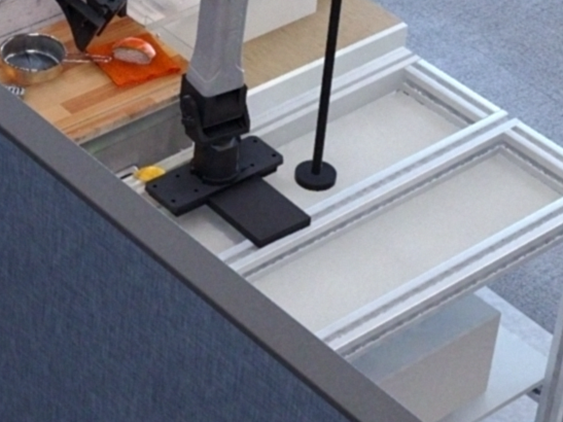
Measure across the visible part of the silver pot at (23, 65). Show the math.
Actual span ≈ 16.3 cm
Edge pixels: (1, 58), (109, 58)
Span in pixels = 109 - 1 = 108 px
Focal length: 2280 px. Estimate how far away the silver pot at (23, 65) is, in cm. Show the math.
Distance = focal length × actual span / span in pixels = 2280 × 16.3 / 108 = 344.1 cm
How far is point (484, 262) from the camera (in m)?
3.045
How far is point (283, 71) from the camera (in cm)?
357.9
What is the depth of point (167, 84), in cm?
333.2
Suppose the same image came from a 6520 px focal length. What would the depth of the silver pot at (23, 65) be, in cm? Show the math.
Distance = focal length × actual span / span in pixels = 6520 × 16.3 / 108 = 984.0 cm
